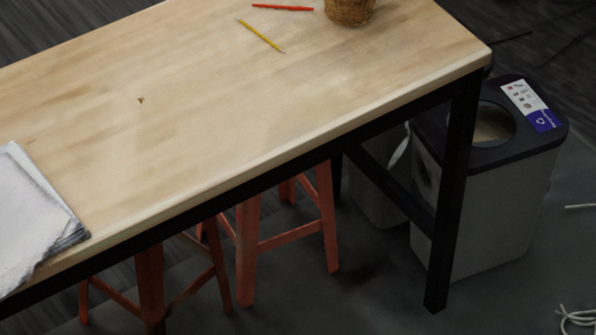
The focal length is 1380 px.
When you look at this picture and think about how far things are from the camera, which would you say is nearer, the spot at pixel [115, 195] or the dark bin lid at pixel [522, 143]? Answer in a sentence. In the comparison between the spot at pixel [115, 195] and the dark bin lid at pixel [522, 143], the closer to the camera is the spot at pixel [115, 195].
When you look at this picture and think about how far things are from the camera, which would you say is nearer, the spot at pixel [566, 49] or the red stool at pixel [245, 273]? Answer in a sentence. In the comparison between the spot at pixel [566, 49] and the red stool at pixel [245, 273], the closer to the camera is the red stool at pixel [245, 273].
When you look at this picture and think about how far things are from the camera, which would you say is nearer, the spot at pixel [354, 221] or the spot at pixel [20, 173]? Answer in a sentence. In the comparison between the spot at pixel [354, 221] and the spot at pixel [20, 173], the closer to the camera is the spot at pixel [20, 173].
